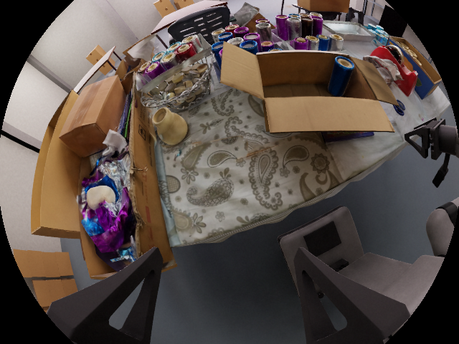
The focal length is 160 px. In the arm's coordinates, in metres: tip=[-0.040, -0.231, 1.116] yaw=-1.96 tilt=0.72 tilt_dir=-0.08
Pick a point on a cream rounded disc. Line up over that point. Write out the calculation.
Cream rounded disc: pixel (92, 199)
Going straight down, the gripper lands at: (267, 221)
Gap right in the picture: about -0.417 m
Gap up in the picture: about 0.044 m
Picture right, in the arm's axes = (cos(yaw), sin(yaw)) = (cos(-1.96), sin(-1.96)) = (-0.379, -0.925)
Picture up, in the arm's axes = (-sin(yaw), cos(yaw)) = (0.925, -0.379)
Move = gap right * picture right + gap up * picture up = -0.417 * (-0.379, -0.925) + 0.044 * (0.925, -0.379) = (0.199, 0.369) m
Target = tip + move = (-0.040, -0.231) + (0.199, 0.369) = (0.159, 0.138) m
Distance to move = sqrt(0.199^2 + 0.369^2) = 0.419 m
Lined up before moving (within 0.02 m)? 0.419 >= 0.02, so no
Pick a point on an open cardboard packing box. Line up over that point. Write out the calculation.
Open cardboard packing box: pixel (298, 100)
Going straight down, the gripper lands at: (267, 221)
Gap right in the picture: about 0.093 m
Gap up in the picture: about 0.214 m
Picture right, in the arm's axes = (cos(yaw), sin(yaw)) = (cos(-1.96), sin(-1.96)) = (-0.379, -0.925)
Picture up, in the arm's axes = (-sin(yaw), cos(yaw)) = (0.925, -0.379)
Move = gap right * picture right + gap up * picture up = 0.093 * (-0.379, -0.925) + 0.214 * (0.925, -0.379) = (0.163, -0.167) m
Target = tip + move = (-0.040, -0.231) + (0.163, -0.167) = (0.123, -0.398) m
Distance to move = sqrt(0.163^2 + (-0.167)^2) = 0.233 m
Lined up before moving (within 0.02 m)? 0.233 >= 0.02, so no
